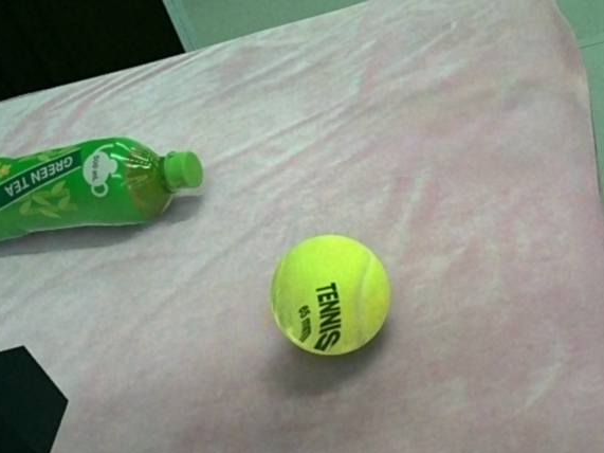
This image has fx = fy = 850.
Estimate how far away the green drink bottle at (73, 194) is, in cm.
66.1
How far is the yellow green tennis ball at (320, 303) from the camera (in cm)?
46.8
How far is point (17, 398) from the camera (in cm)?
24.0
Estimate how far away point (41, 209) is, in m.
0.666
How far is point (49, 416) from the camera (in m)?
0.253
